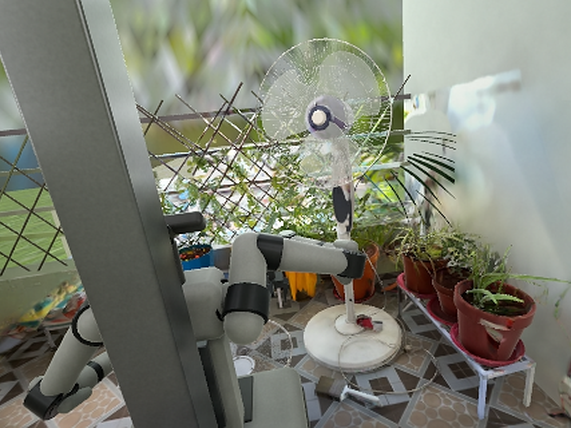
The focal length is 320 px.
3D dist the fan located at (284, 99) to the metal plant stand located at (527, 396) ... 118 centimetres
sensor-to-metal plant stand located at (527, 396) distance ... 94 centimetres
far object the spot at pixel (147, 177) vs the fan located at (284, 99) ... The fan located at (284, 99)
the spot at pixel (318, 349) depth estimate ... 128 centimetres
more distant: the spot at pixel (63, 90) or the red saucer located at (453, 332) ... The red saucer located at (453, 332)
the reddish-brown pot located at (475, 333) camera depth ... 92 centimetres
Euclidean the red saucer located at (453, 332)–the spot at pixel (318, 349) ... 51 centimetres
